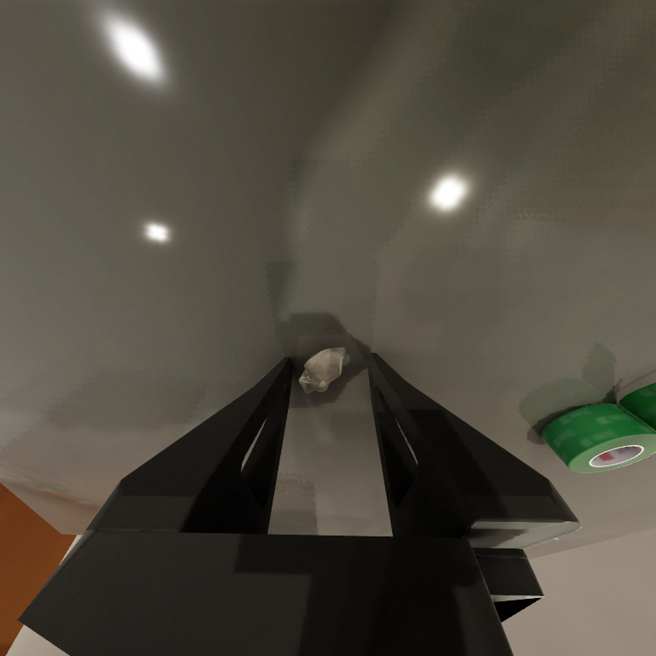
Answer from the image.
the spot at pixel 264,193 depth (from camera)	0.073 m.
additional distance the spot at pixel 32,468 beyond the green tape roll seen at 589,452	0.042 m.
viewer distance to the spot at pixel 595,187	0.074 m.
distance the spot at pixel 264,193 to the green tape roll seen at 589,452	0.246 m.
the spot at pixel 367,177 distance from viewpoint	0.071 m.
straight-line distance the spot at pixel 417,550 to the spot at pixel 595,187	0.128 m.
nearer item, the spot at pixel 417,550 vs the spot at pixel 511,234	The spot at pixel 417,550.
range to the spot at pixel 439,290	0.095 m.
